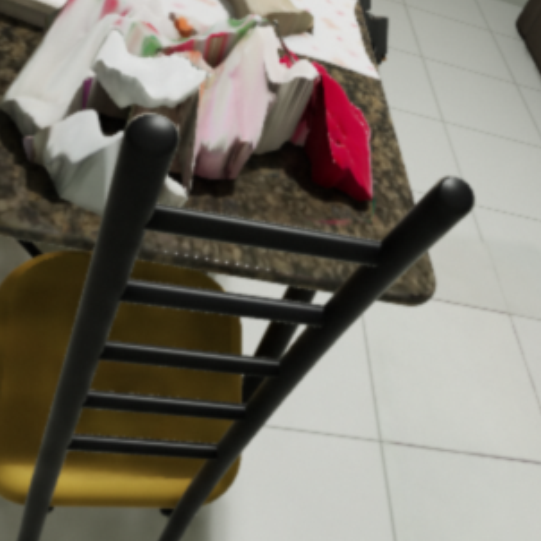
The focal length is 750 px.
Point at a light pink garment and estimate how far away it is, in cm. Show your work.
Pixel: (251, 103)
Opposite edges: (205, 177), (264, 39)
Apparent span = √((264 − 205)² + (177 − 39)²) = 150 px
Actual span ≈ 17.1 cm
Depth = focal length × actual span / apparent span = 750 × 17.1 / 150 = 85.5 cm
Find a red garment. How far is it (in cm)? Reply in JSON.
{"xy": [339, 137], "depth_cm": 91.7}
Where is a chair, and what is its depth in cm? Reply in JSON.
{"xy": [120, 368], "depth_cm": 94.6}
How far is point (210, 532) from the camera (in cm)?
134.2
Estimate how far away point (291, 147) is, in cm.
95.1
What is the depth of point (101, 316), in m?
0.49
